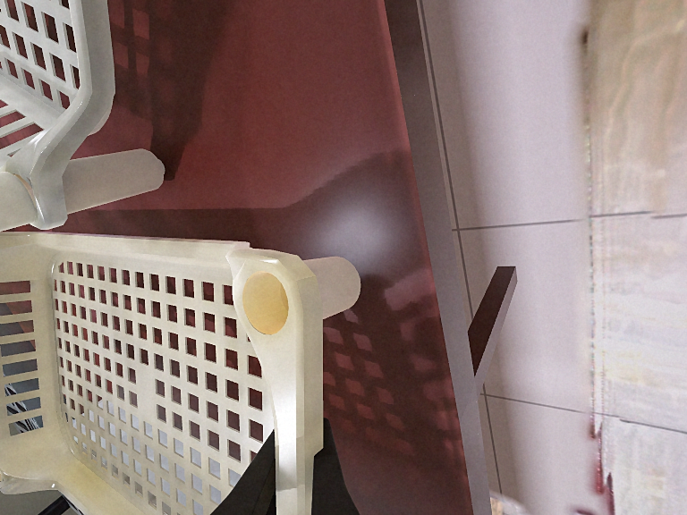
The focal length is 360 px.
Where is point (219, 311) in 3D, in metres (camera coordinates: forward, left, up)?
(0.166, 0.058, -0.025)

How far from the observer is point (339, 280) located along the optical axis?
0.358 feet

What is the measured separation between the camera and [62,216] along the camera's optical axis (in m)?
0.133

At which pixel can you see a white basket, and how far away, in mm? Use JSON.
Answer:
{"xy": [58, 140], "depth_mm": 120}

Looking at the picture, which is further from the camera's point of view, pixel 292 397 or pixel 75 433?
pixel 75 433

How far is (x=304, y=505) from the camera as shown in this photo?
94mm

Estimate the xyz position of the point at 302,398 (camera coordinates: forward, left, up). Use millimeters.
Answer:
(91, 10, -36)

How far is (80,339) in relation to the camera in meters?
0.251

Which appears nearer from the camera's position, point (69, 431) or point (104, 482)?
point (104, 482)

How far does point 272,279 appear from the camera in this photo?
10.7cm

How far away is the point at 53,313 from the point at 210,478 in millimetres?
193

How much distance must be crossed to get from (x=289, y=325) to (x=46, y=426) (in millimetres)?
306

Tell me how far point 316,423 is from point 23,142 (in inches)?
6.68

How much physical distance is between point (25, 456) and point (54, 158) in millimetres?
267

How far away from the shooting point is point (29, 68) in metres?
0.167

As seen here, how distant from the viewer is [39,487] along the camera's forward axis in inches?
10.07

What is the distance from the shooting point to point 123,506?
8.99 inches

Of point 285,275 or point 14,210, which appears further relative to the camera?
point 14,210

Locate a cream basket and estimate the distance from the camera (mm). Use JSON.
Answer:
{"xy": [318, 290], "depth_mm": 94}
